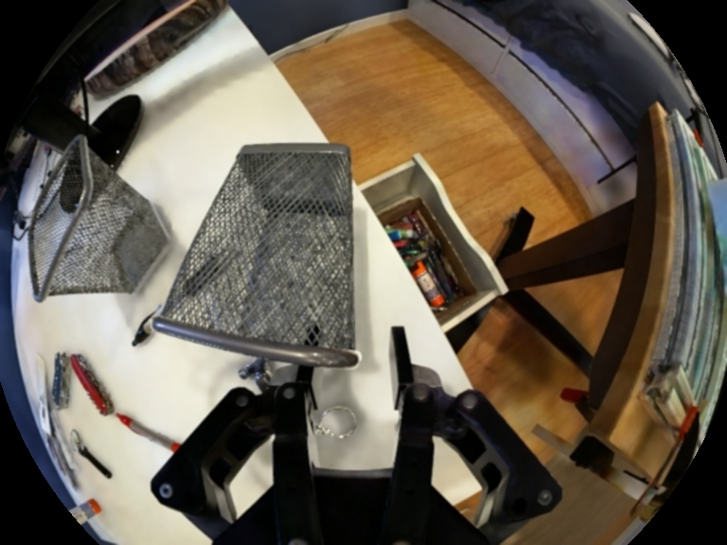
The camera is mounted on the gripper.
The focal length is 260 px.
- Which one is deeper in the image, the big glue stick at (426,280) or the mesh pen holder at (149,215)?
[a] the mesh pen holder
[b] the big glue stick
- b
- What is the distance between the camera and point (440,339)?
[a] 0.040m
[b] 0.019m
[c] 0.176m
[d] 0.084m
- c
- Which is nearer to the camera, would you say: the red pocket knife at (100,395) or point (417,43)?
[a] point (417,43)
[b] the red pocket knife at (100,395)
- b
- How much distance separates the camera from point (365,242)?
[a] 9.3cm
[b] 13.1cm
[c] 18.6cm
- c
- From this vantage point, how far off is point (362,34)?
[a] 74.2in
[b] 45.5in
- b
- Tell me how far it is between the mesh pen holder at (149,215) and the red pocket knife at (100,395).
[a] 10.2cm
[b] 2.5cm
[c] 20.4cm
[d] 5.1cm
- c
